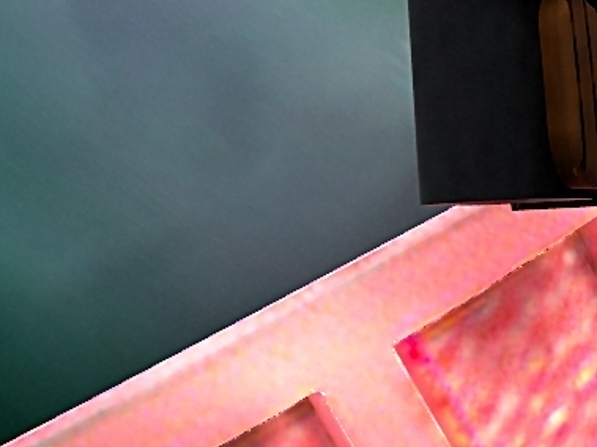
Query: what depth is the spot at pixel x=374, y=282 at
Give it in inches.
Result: 4.9
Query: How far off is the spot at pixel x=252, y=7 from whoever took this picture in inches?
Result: 7.1
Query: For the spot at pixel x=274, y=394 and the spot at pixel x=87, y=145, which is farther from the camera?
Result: spot at pixel x=87, y=145
